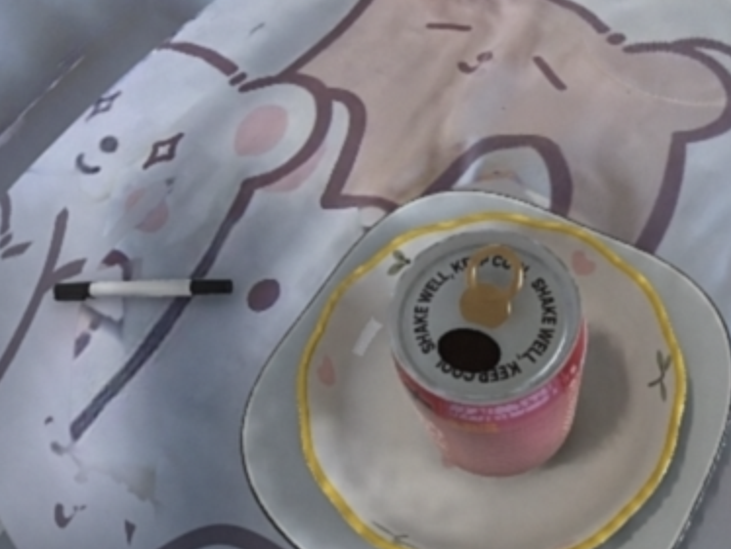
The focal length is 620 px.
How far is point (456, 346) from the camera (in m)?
0.183
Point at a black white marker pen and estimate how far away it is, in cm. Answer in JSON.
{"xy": [129, 288], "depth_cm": 34.8}
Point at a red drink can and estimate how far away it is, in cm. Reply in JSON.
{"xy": [520, 319], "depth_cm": 18.3}
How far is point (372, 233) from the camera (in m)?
0.292
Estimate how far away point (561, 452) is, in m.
0.242
